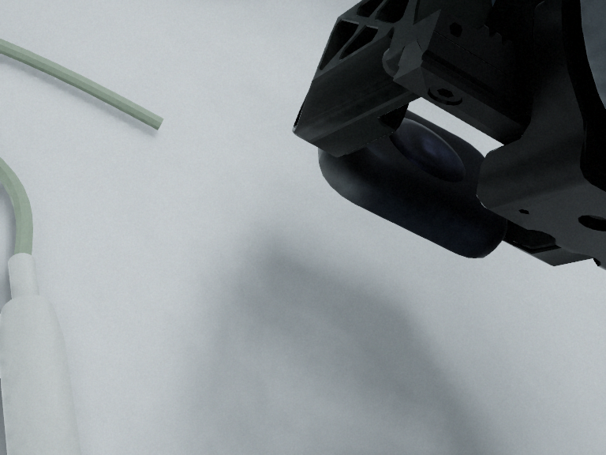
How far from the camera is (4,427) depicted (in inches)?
7.28

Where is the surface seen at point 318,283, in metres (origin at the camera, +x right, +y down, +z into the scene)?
(0.004, 0.014, 0.274)

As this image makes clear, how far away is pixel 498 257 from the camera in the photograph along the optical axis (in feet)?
1.124

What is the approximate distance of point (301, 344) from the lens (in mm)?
250

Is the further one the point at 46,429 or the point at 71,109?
the point at 71,109

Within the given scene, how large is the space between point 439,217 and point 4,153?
10.1 cm

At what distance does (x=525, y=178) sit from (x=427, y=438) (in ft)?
0.321

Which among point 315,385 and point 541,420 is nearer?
point 315,385

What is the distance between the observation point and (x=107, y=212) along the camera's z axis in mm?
248

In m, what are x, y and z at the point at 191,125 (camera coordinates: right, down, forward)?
(-0.032, -0.029, 0.301)

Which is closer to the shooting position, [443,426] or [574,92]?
[574,92]

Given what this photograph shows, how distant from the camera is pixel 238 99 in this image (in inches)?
12.96

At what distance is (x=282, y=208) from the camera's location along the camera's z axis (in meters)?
0.293

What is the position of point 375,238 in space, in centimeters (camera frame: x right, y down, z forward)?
(2.1, 0.3, 30.9)

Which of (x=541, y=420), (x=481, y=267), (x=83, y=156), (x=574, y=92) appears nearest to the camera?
(x=574, y=92)

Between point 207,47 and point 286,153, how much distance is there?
5.2cm

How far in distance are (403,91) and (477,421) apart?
0.359ft

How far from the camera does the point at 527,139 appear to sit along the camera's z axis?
17.0 cm

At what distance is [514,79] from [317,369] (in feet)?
0.326

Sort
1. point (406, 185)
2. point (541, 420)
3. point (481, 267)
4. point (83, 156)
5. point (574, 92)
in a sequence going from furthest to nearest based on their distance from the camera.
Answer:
point (481, 267) > point (541, 420) > point (83, 156) > point (406, 185) > point (574, 92)

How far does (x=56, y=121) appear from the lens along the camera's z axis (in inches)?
10.47

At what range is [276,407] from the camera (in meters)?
0.228

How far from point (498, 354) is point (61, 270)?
130 millimetres
